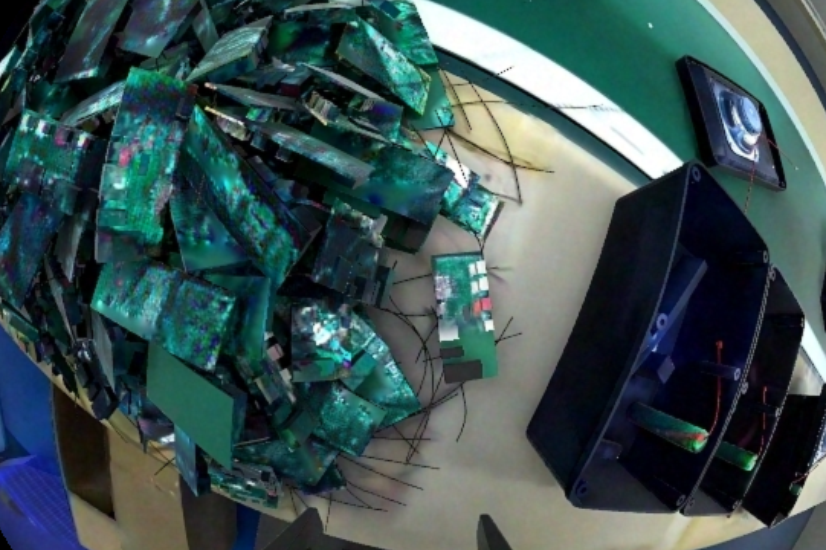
How far left or right should I steer the arm to line up with the black base shell at (x=657, y=376)? Answer in a sentence.
=> It comes to 185 millimetres right.
Of the black speaker housing at (x=718, y=136) and the green circuit board at (x=471, y=300), which do my fingertips lie closer to? Tell me briefly.
=> Should be the green circuit board.
At what distance from the camera does the black base shell at (x=657, y=376) appear? Answer in a sentence.
=> It's about 214 millimetres away.
What forward advance puts the fingertips level with the surface at (x=487, y=471)? Tell me briefly.
=> Close to 113 millimetres.
Could you tell me the side and height adjustment to line the gripper up with the loose circuit board at (x=52, y=216)? Answer in a sentence.
=> Correction is 167 millimetres left and 118 millimetres up.
